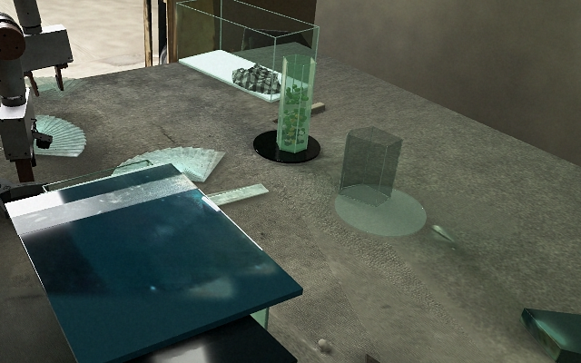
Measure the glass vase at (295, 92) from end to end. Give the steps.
True size ~ 23.8 cm
Endpoints: (289, 151), (300, 55)
Size in the image = sqrt((300 - 289)**2 + (151 - 55)**2) = 97 px
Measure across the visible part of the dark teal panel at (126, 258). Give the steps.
True size ~ 25.7 cm
Endpoints: (43, 290), (231, 219)
Size in the image = sqrt((231 - 43)**2 + (290 - 219)**2) = 201 px
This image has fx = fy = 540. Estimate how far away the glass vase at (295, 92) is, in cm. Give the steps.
Distance from the camera = focal length * true size / size in the image = 540 * 23.8 / 97 = 132.5 cm
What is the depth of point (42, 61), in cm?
131.9
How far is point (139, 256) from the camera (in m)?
0.690
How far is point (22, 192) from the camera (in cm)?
111.8
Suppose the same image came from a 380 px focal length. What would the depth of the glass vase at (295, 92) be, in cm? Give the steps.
Distance from the camera = focal length * true size / size in the image = 380 * 23.8 / 97 = 93.2 cm
